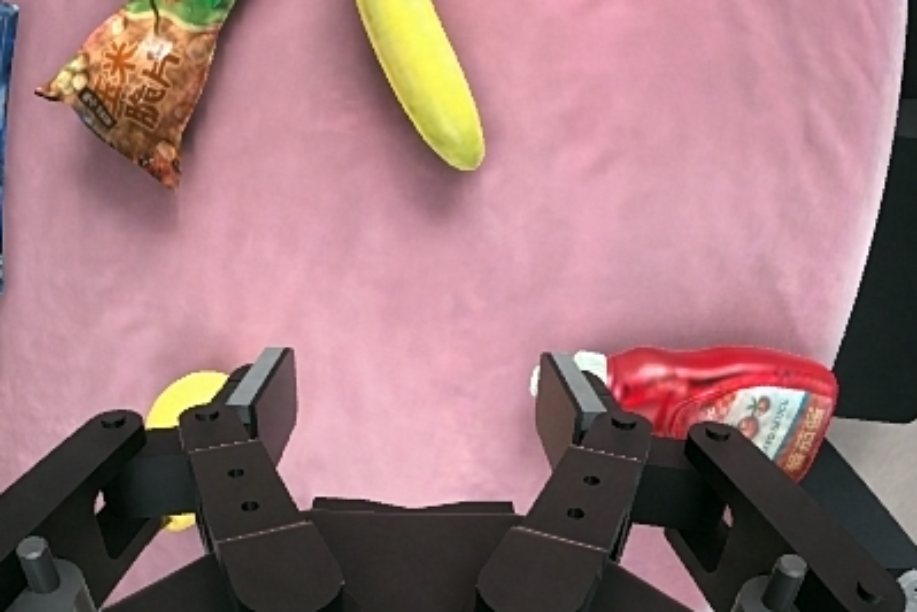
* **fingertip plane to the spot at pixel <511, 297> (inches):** 6.3
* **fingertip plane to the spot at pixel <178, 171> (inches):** 6.4
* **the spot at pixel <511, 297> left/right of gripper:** right
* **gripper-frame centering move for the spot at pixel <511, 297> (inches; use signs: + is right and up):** 1.9, -0.9
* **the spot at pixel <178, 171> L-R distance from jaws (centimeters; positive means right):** -13.1
